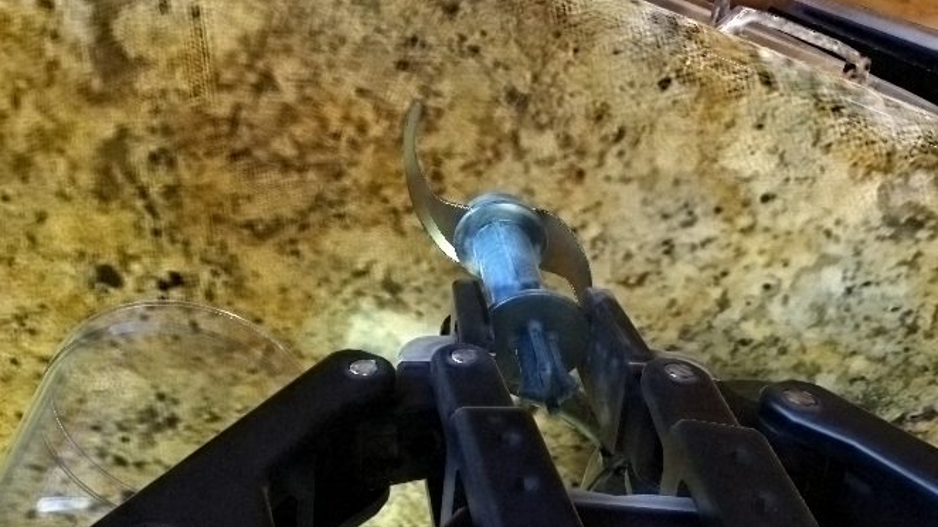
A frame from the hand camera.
Q: What's the hand-relative offset to the silver handle at 860,64, in cm? Positive means right and down and forward.
A: 19.6, -5.0, 19.8
